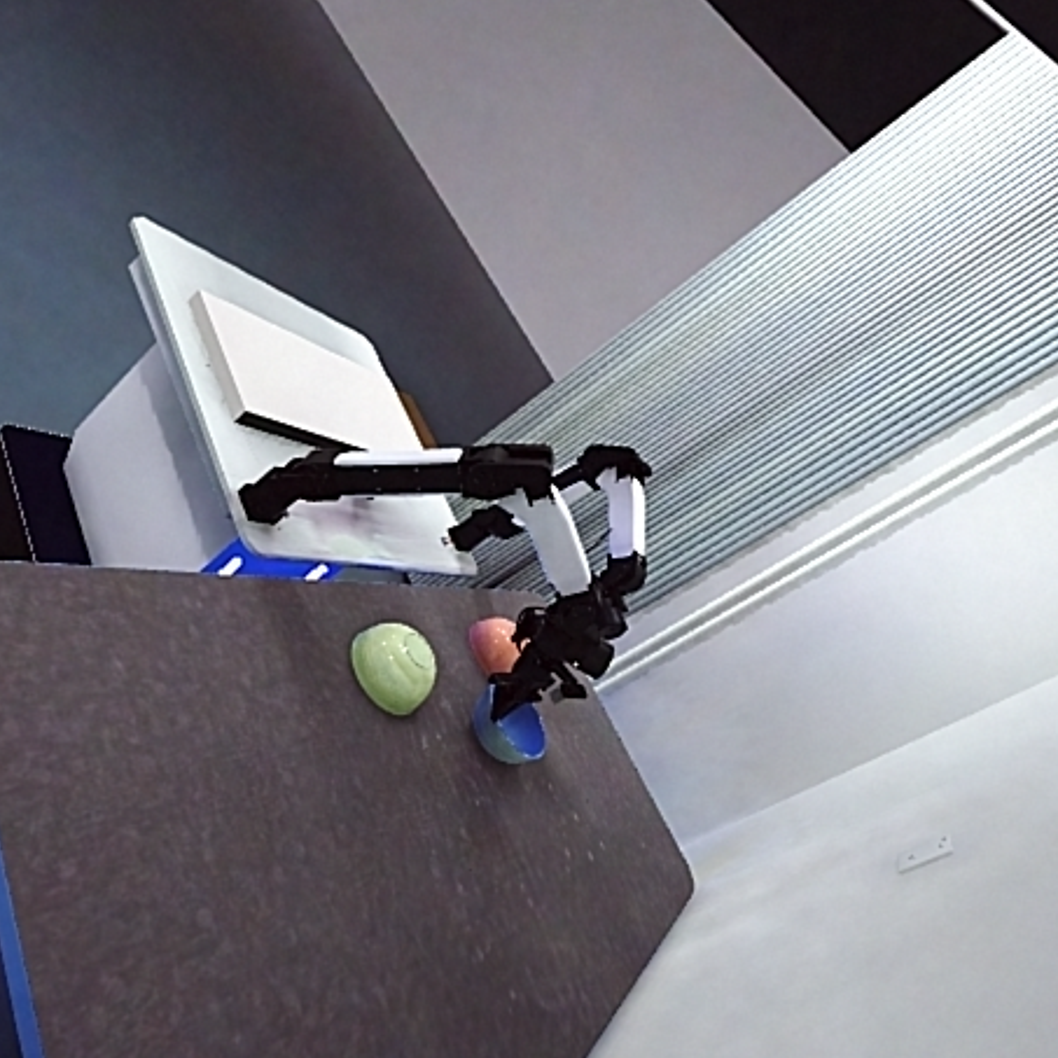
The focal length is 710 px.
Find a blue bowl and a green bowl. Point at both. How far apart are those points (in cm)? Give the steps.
Blue bowl: pixel (524, 734), depth ≈ 128.0 cm
Green bowl: pixel (381, 673), depth ≈ 104.7 cm
Gap across the image ≈ 27.1 cm
Depth gap = 128.0 − 104.7 = 23.3 cm
Distance = √(gap across the image² + depth gap²) = √(27.1² + 23.3²) = 35.7 cm
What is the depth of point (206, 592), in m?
0.915
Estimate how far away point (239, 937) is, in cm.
68.9
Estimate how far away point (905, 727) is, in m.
2.011
